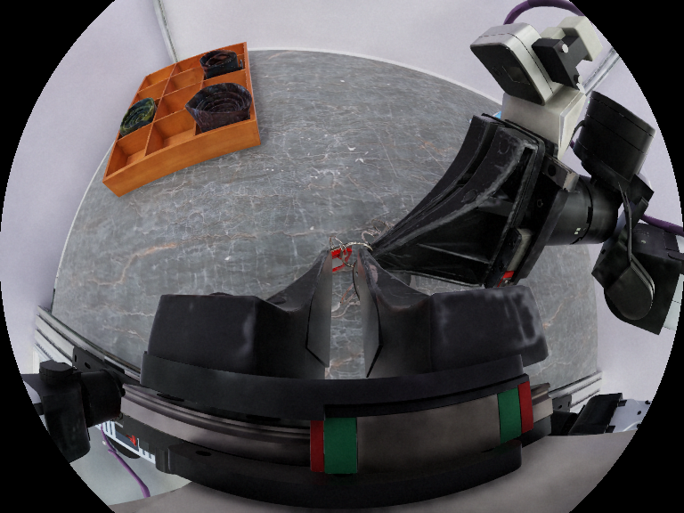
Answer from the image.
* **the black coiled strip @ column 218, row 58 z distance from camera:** 30 centimetres
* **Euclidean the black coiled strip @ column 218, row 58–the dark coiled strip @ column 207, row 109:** 19 centimetres
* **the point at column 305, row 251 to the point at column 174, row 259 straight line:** 17 centimetres
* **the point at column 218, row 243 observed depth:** 26 centimetres
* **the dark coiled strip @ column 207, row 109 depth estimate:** 25 centimetres
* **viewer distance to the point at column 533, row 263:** 11 centimetres
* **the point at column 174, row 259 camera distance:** 24 centimetres
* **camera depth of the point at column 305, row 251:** 27 centimetres
